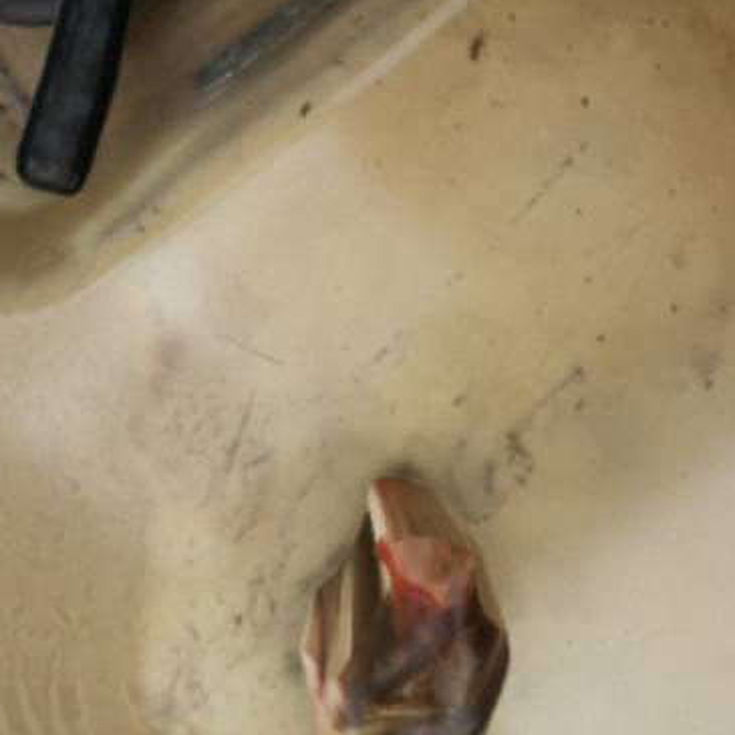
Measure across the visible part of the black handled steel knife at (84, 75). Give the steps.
True size ≈ 2.6 cm
Edges: (42, 63), (116, 85)
Size in the image = sqrt((116 - 42)^2 + (85 - 63)^2) = 77 px
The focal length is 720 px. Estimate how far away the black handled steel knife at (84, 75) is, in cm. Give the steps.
Distance from the camera = focal length * true size / size in the image = 720 * 2.6 / 77 = 24.3 cm
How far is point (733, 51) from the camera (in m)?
0.245
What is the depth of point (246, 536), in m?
0.269
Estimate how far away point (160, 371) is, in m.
0.258
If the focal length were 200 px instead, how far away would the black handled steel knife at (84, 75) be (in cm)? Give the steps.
Distance from the camera = focal length * true size / size in the image = 200 * 2.6 / 77 = 6.8 cm
